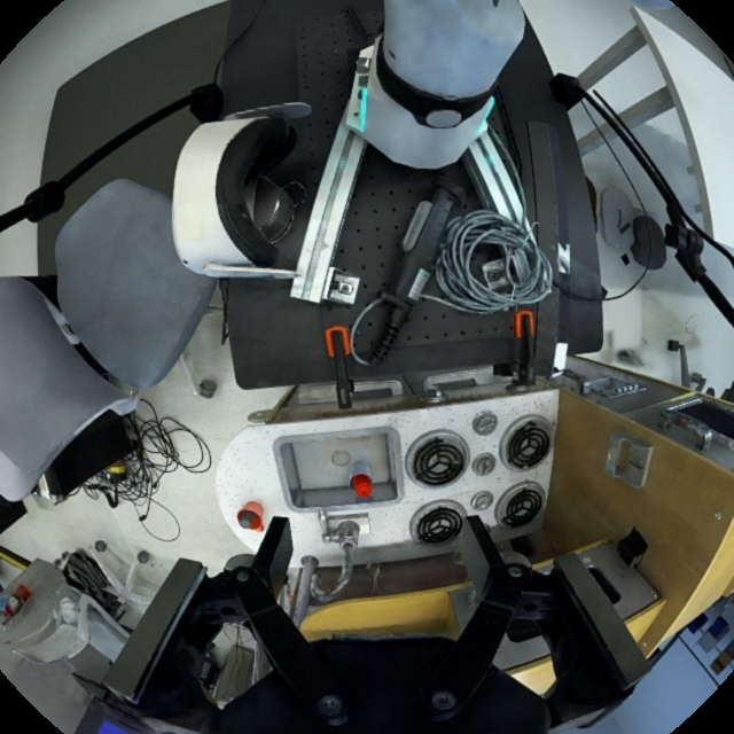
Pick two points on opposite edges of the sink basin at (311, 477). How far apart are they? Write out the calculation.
Real span ≈ 25.4 cm
Edge pixels: (278, 476), (402, 464)
Span in pixels = √((402 − 278)² + (476 − 464)²) = 125 px
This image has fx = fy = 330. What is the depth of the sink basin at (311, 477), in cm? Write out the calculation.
Depth = focal length × real span / span in pixels = 330 × 25.4 / 125 = 67.1 cm
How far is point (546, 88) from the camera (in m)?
0.368
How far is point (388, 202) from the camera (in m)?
0.401
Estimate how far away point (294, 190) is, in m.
0.404
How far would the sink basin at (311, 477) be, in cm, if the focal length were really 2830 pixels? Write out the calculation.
Depth = focal length × real span / span in pixels = 2830 × 25.4 / 125 = 575.1 cm
